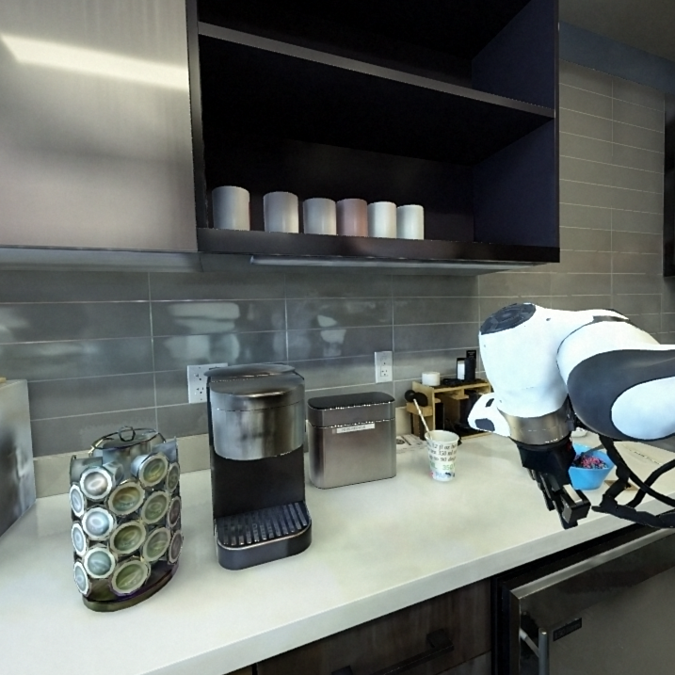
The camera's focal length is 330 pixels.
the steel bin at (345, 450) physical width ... 9.6 inches
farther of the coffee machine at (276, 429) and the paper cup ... the paper cup
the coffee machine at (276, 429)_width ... 7.8 inches
